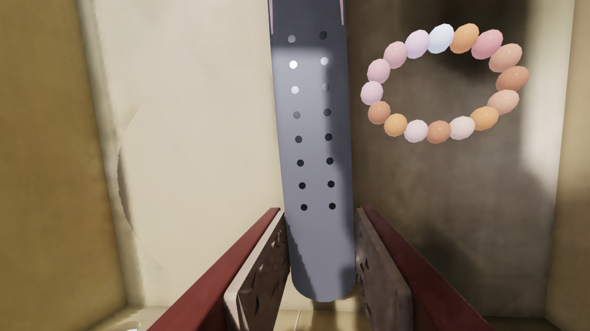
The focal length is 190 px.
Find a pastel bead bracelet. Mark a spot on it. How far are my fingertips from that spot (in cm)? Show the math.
Where the fingertips would meet: at (321, 239), depth ≈ 6.9 cm
Pastel bead bracelet: at (505, 101), depth ≈ 7.1 cm
Ahead = object depth - fingertip depth = 7.1 - 6.9 = 0.2 cm
Right of the fingertips ≈ 6.8 cm
Down from the fingertips ≈ -5.0 cm
Straight-line distance = √(ahead² + right² + down²) = √(0.2² + 6.8² + (-5.0)²) = 8.4 cm
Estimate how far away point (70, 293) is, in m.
0.091
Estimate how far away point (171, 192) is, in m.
0.103
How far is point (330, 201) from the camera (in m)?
0.061
